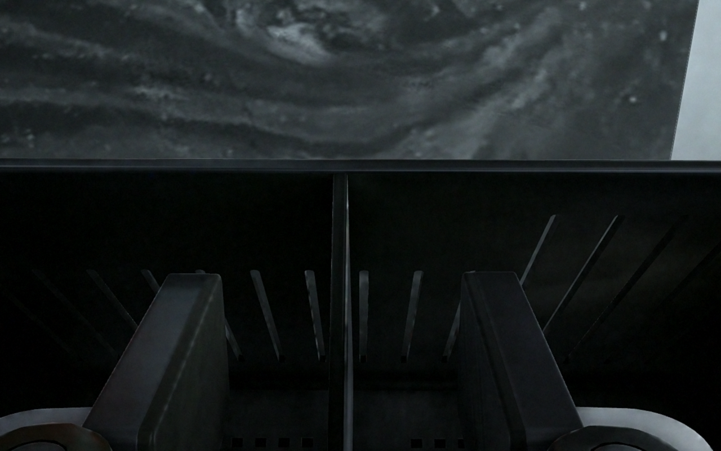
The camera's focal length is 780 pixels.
In this photo, does point (623, 198) lie less than 29 centimetres from the point the shot was taken from? (Y/N)

Y

Of point (206, 450) and point (298, 78), which has the smaller depth?

point (206, 450)

Estimate, in the real 3D scene, the distance from point (150, 286) to point (299, 325). In cm, please.

3.4

How far is point (299, 325) beyond point (158, 229) as seen from the camera? In cm, please.

4.0

